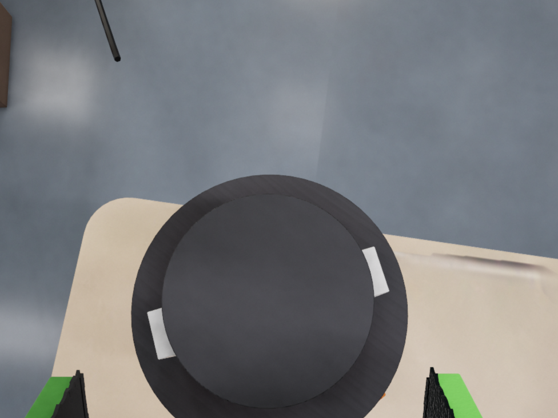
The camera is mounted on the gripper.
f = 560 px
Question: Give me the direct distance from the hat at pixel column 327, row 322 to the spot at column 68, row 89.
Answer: The distance is about 4.7 feet.

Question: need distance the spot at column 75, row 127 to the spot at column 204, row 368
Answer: That's roughly 4.5 feet.

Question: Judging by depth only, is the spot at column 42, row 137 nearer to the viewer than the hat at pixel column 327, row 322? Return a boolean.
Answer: false

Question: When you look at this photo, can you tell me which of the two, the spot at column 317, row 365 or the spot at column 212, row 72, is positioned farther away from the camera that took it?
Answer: The more distant is the spot at column 212, row 72.

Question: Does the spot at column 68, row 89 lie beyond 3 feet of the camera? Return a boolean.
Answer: true

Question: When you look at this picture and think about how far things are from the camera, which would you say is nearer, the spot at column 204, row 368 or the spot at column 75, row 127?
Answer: It's the spot at column 204, row 368.

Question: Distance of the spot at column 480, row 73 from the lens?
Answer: About 4.8 feet from the camera.

